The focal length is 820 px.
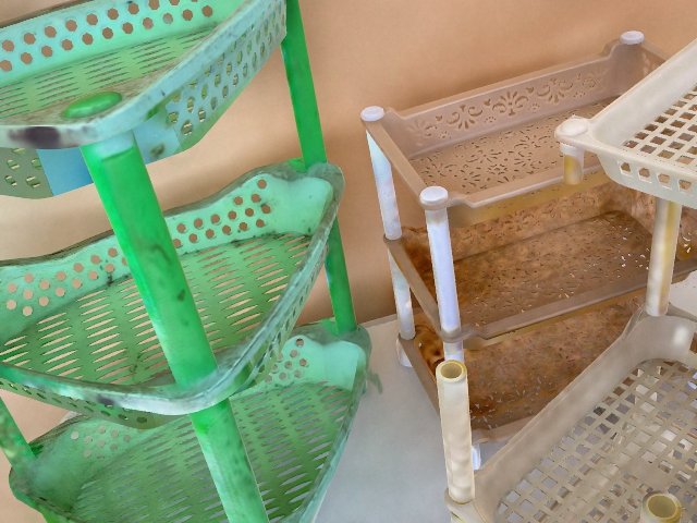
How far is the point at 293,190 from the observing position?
2.592 ft

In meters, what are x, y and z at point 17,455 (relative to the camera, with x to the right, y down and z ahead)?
(-0.320, 0.188, 0.789)

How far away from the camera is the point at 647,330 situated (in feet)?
2.37

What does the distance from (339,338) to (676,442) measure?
0.37 m

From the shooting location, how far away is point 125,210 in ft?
1.57

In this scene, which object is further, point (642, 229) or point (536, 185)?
point (642, 229)

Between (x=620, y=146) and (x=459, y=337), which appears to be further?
(x=459, y=337)

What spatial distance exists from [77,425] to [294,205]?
0.33 m

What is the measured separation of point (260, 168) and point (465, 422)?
1.177ft

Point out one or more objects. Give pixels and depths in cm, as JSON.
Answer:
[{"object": "green corner rack", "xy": [94, 137], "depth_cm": 44.1}, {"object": "cream tray", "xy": [619, 120], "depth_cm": 60.9}, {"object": "cream leg", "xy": [454, 391], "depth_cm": 52.4}]

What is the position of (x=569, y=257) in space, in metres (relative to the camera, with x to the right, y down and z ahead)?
(0.235, -0.004, 0.869)

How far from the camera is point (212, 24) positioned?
26.77 inches

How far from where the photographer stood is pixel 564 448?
669 millimetres

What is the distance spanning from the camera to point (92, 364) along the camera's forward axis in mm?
699

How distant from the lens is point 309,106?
0.72 meters

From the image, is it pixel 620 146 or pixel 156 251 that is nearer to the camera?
pixel 156 251

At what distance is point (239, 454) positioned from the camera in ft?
2.04

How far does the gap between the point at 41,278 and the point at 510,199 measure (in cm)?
43.0
